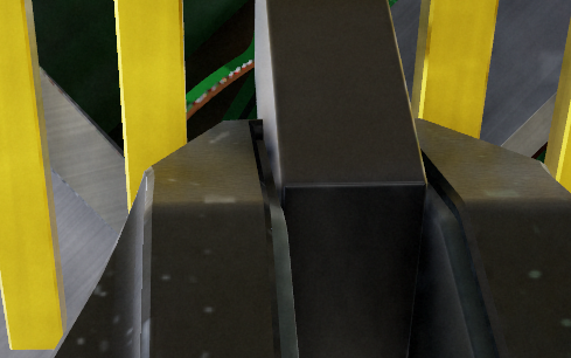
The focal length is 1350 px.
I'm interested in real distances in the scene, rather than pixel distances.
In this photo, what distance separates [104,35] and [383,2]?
22.7cm

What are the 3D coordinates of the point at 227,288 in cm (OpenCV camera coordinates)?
(-0.3, 0.6, 7.4)

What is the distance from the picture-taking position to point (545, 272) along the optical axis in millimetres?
75

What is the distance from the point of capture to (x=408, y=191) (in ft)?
0.28

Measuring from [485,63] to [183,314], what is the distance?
61 millimetres

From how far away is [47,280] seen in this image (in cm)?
14.0

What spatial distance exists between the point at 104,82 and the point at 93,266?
13.2 centimetres

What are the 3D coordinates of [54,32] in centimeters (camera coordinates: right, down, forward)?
(-5.4, -3.4, 31.1)

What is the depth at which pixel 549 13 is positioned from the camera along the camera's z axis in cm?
18.6

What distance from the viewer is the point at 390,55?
0.308 ft

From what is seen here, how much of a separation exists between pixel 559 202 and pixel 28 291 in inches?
2.93

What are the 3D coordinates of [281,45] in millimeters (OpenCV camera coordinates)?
(0, -9, 95)

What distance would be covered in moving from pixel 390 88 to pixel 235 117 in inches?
7.37

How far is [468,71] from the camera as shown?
0.12m

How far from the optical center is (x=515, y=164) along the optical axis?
91mm

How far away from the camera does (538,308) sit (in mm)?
73

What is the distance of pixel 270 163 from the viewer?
9.7 centimetres
